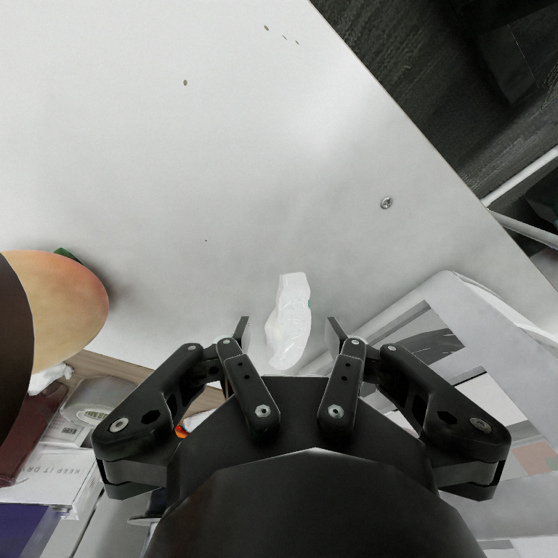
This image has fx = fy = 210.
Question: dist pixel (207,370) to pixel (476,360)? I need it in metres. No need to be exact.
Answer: Best guess: 0.15 m.

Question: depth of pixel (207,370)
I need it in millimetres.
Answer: I'd estimate 116 mm.

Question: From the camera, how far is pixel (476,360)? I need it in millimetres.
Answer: Around 116 mm.

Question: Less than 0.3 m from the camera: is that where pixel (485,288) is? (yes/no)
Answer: Yes

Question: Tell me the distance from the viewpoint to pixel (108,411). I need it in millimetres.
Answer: Estimated at 355 mm.

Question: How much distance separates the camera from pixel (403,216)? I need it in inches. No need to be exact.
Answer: Somewhere near 5 in.

